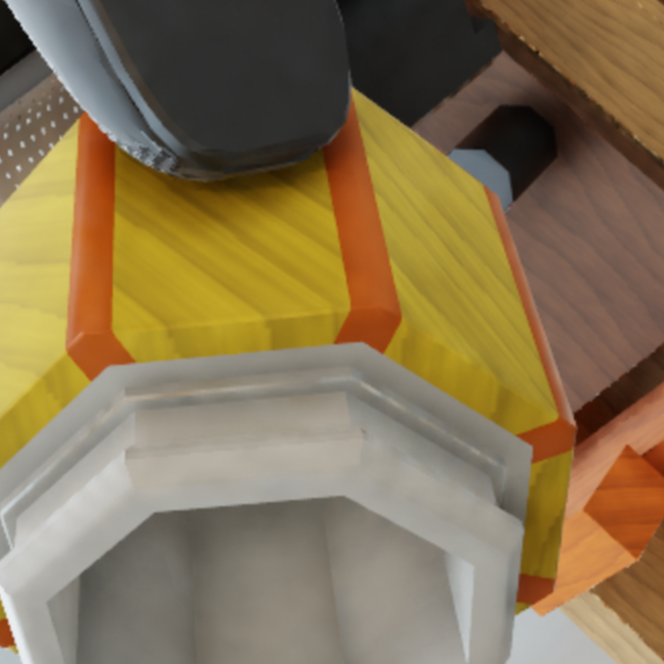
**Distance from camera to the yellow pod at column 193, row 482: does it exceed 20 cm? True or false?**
false

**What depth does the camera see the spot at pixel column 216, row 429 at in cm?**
8.4 cm, roughly.

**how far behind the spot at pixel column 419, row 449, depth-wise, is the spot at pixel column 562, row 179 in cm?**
That's about 15.6 cm.

